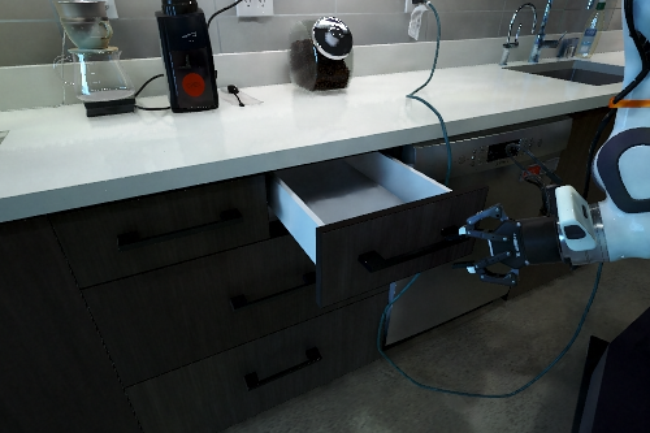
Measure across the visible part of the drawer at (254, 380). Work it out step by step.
True span ≈ 71.0 cm
Edges: (139, 424), (378, 334)
Span in pixels = √((378 - 139)² + (424 - 334)²) = 255 px
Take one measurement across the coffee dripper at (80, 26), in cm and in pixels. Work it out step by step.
True span ≈ 10.0 cm
Edges: (65, 30), (107, 20)
Span in pixels = √((107 - 65)² + (30 - 20)²) = 43 px
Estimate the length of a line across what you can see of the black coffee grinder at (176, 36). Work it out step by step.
True span ≈ 11.6 cm
Edges: (158, 40), (207, 32)
Span in pixels = √((207 - 158)² + (40 - 32)²) = 50 px
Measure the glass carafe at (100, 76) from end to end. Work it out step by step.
True span ≈ 16.0 cm
Edges: (60, 79), (127, 74)
Span in pixels = √((127 - 60)² + (79 - 74)²) = 67 px
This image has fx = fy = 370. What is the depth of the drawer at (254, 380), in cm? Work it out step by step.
Distance = focal length × true span / span in pixels = 370 × 71.0 / 255 = 103.0 cm
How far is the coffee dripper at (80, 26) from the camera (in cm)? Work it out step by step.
Distance = focal length × true span / span in pixels = 370 × 10.0 / 43 = 86.0 cm
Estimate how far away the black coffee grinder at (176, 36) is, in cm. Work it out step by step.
Distance = focal length × true span / span in pixels = 370 × 11.6 / 50 = 85.8 cm
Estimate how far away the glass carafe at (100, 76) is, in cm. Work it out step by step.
Distance = focal length × true span / span in pixels = 370 × 16.0 / 67 = 88.4 cm
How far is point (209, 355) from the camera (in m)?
0.93
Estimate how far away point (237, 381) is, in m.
1.02
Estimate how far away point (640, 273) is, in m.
1.77
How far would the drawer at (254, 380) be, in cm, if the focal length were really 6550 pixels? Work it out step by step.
Distance = focal length × true span / span in pixels = 6550 × 71.0 / 255 = 1823.7 cm
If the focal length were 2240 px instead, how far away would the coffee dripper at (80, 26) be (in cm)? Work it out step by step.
Distance = focal length × true span / span in pixels = 2240 × 10.0 / 43 = 520.9 cm
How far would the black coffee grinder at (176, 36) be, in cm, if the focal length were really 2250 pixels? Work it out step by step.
Distance = focal length × true span / span in pixels = 2250 × 11.6 / 50 = 522.0 cm
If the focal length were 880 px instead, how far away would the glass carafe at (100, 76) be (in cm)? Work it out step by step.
Distance = focal length × true span / span in pixels = 880 × 16.0 / 67 = 210.1 cm
